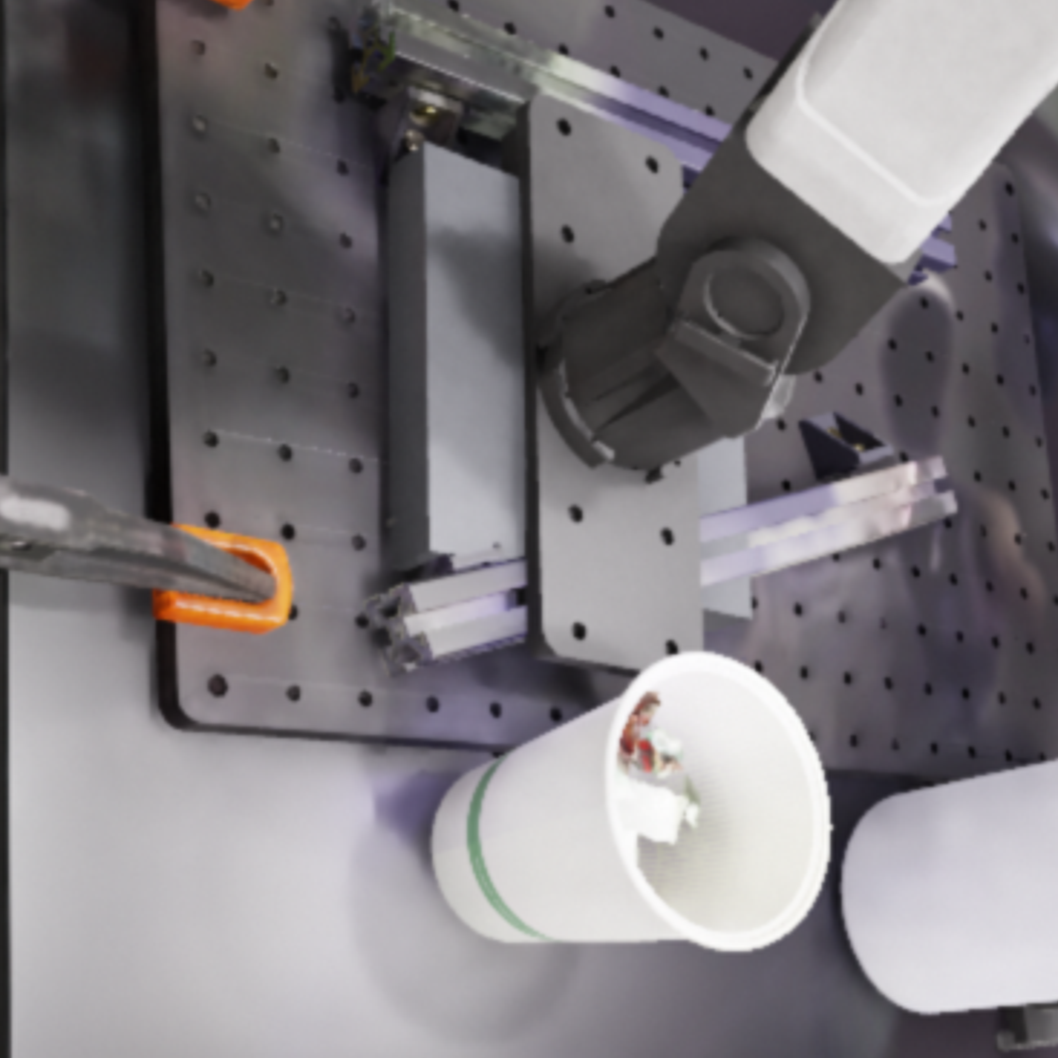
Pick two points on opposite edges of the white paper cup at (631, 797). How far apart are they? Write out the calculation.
Physical size ≈ 12.5 cm
Endpoints: (447, 790), (829, 806)
Apparent size = √((829 - 447)² + (806 - 790)²) = 382 px
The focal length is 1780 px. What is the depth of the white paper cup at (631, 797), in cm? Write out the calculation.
Depth = focal length · physical size / apparent size = 1780 · 12.5 / 382 = 58.2 cm
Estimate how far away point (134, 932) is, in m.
0.512
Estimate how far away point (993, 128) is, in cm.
45.0
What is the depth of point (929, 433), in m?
0.784
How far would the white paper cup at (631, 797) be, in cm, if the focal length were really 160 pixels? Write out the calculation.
Depth = focal length · physical size / apparent size = 160 · 12.5 / 382 = 5.2 cm
